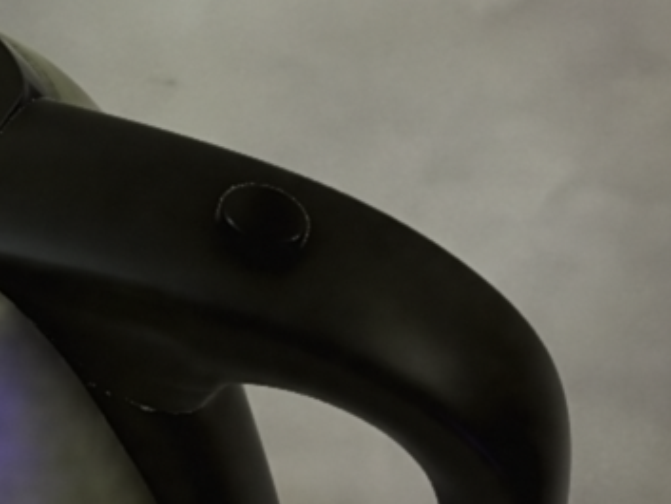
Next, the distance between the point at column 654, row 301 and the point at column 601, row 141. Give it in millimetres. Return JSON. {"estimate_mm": 58}
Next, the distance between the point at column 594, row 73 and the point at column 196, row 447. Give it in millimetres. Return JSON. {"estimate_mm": 325}
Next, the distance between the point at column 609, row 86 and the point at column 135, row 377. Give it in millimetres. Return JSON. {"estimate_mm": 344}
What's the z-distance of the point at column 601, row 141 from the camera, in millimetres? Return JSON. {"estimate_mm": 924}
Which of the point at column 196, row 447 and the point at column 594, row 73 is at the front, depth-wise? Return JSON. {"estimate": "point at column 196, row 447"}
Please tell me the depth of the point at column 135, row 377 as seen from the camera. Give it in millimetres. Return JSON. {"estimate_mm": 620}
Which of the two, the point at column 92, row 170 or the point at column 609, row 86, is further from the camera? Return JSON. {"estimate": "point at column 609, row 86"}
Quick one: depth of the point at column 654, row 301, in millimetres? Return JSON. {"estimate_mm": 887}
